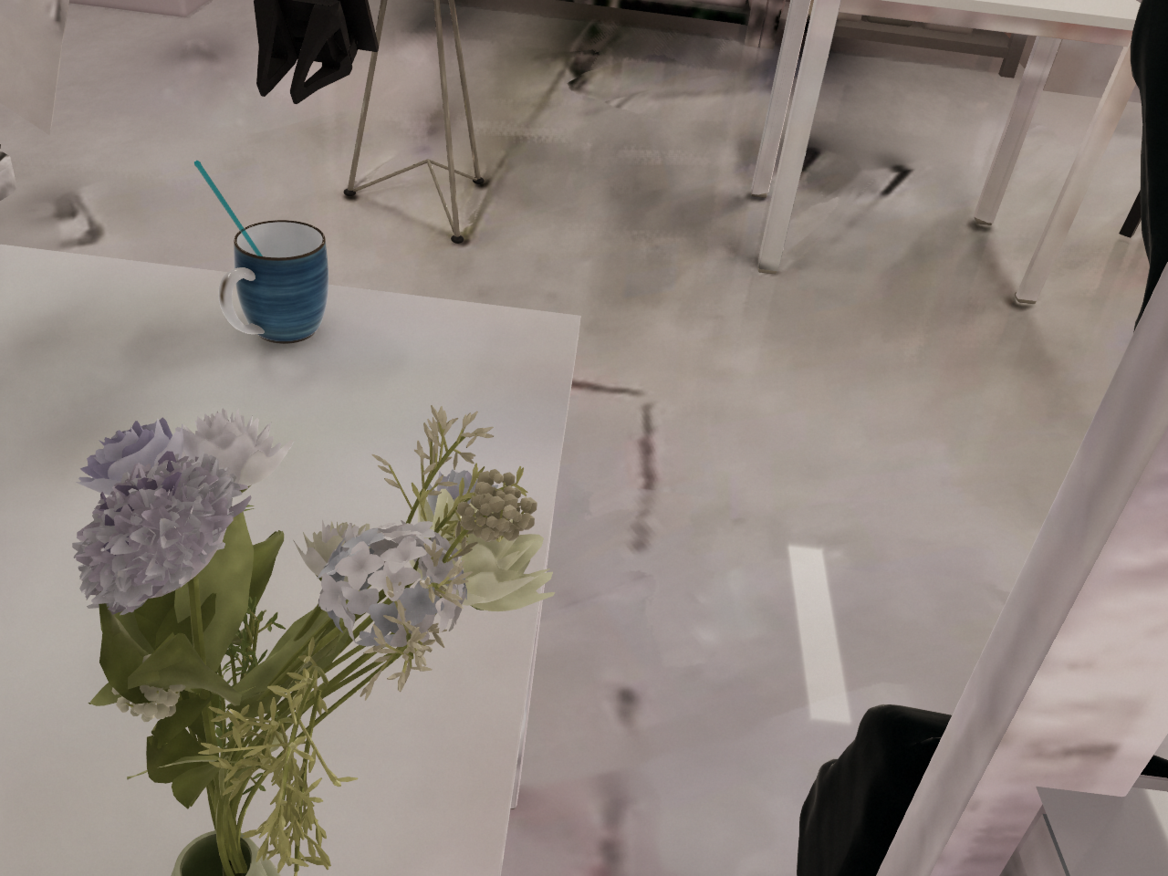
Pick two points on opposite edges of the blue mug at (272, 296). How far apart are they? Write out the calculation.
True size ~ 11.3 cm
Opposite edges: (265, 340), (285, 220)
Size in the image = sqrt((285 - 265)**2 + (340 - 220)**2) = 122 px
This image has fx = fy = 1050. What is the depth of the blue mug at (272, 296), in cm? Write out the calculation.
Distance from the camera = focal length * true size / size in the image = 1050 * 11.3 / 122 = 97.3 cm
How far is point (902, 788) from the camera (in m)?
0.412
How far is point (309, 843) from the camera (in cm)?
31.8
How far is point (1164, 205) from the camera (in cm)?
27.7
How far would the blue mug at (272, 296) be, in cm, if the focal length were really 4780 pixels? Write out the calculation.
Distance from the camera = focal length * true size / size in the image = 4780 * 11.3 / 122 = 442.7 cm
